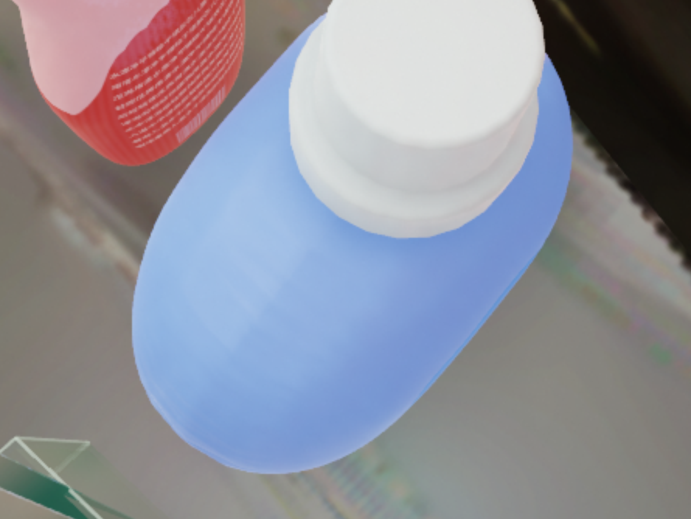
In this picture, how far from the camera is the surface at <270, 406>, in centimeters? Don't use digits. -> Twenty-two centimetres.
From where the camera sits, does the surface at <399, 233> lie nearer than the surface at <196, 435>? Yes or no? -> Yes.
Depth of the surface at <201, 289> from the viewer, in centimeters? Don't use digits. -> Twenty-two centimetres.
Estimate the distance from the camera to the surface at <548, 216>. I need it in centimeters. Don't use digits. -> Twenty-four centimetres.
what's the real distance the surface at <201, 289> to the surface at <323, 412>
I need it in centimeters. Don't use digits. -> Four centimetres.
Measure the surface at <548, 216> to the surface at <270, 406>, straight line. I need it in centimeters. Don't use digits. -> Eight centimetres.
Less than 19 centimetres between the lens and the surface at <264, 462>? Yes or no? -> No.
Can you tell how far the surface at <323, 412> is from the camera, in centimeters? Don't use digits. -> Twenty-three centimetres.
